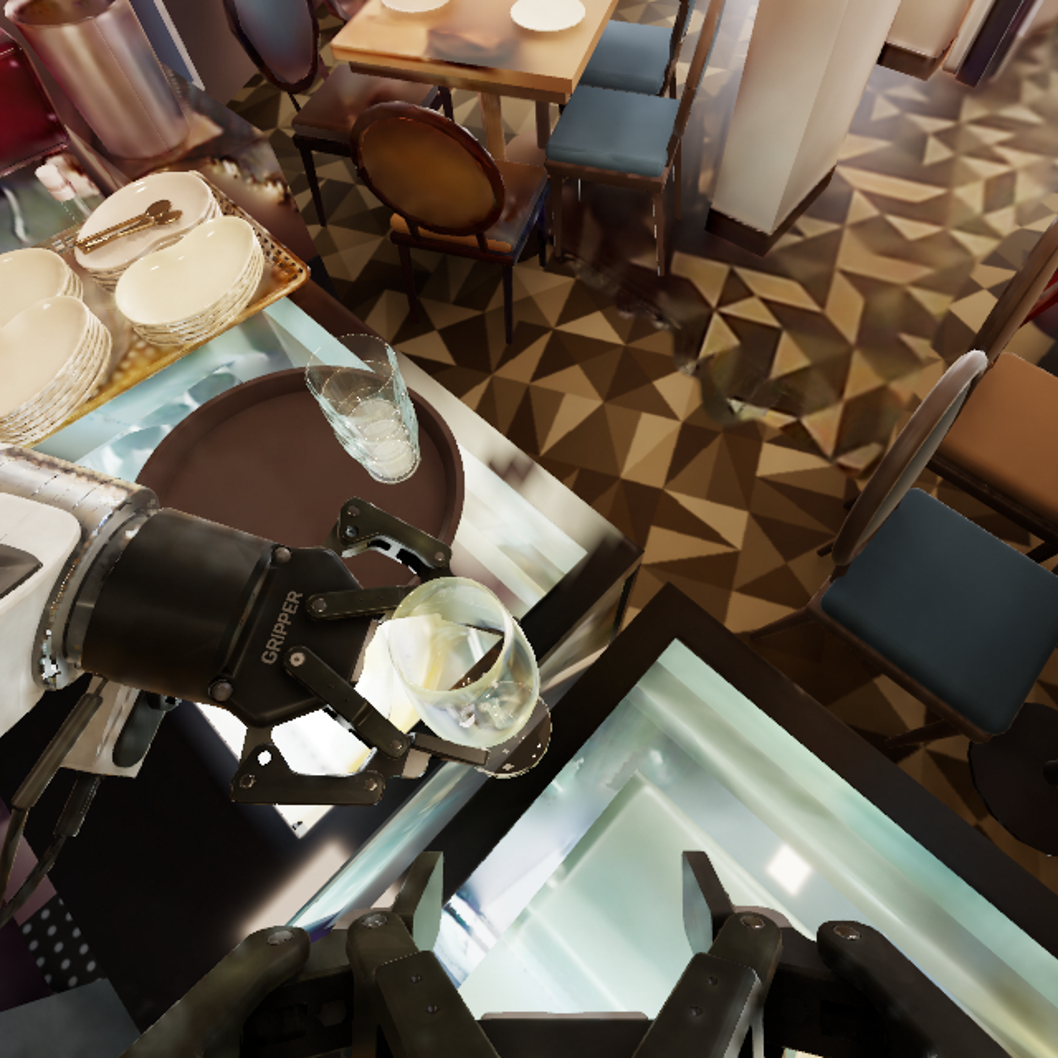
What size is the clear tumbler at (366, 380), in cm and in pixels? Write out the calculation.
Real size: about 8.3 cm
Endpoints: (305, 380), (401, 380)
Size in the image = 401 - 305 = 96 px
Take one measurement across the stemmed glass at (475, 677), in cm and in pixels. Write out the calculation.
Real size: about 5.4 cm
Endpoints: (415, 707), (532, 649)
Size in the image = sqrt((532 - 415)^2 + (707 - 649)^2) = 131 px
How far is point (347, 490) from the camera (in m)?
0.655
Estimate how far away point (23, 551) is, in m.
0.196
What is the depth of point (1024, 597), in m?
1.368
